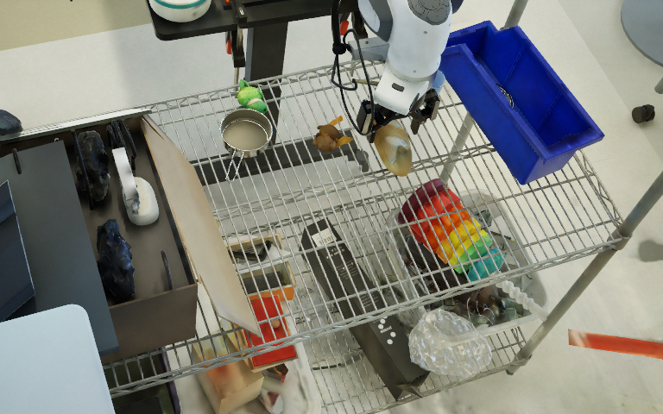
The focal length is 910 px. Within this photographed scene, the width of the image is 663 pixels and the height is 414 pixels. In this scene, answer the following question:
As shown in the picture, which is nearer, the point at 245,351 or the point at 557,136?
the point at 245,351

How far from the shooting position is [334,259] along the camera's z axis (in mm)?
2119

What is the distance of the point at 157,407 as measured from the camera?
135.3cm

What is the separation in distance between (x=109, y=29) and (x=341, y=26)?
38.79 inches

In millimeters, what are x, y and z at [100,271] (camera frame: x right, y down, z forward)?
(-332, 92, 1306)

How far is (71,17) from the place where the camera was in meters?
2.71

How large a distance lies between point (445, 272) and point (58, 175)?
1.12 m

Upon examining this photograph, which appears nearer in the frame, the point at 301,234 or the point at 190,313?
the point at 190,313

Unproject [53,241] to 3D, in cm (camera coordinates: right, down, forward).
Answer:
(-37.8, 4.7, 123.4)

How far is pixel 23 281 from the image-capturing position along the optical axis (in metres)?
1.16

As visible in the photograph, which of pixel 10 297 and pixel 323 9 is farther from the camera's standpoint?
pixel 323 9

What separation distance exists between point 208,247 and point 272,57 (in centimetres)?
72.7

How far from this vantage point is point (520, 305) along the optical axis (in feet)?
7.28

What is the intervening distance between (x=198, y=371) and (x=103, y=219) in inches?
11.66

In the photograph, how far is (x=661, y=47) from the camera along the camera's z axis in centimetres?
293.5

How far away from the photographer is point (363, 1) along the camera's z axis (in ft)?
4.86

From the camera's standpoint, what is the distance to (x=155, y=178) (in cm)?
143.3

